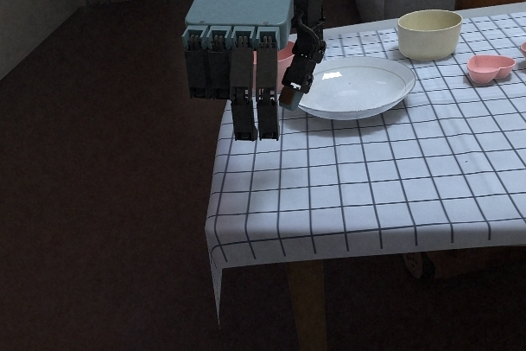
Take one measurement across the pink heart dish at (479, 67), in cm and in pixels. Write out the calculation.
True size ≈ 6.8 cm
Edge pixels: (467, 68), (513, 68)
Size in the image = 513 - 467 = 46 px
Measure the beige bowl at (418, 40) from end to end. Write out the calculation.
True size ≈ 10.2 cm
Edge pixels: (398, 35), (459, 35)
Size in the image = 459 - 398 = 61 px
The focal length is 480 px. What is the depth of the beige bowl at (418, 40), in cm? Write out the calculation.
Depth = focal length · true size / size in the image = 480 · 10.2 / 61 = 80.3 cm
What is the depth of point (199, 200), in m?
1.848
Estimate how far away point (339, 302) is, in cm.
138.7
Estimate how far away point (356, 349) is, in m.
1.260
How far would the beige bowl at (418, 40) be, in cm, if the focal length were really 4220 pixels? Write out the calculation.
Depth = focal length · true size / size in the image = 4220 · 10.2 / 61 = 705.6 cm
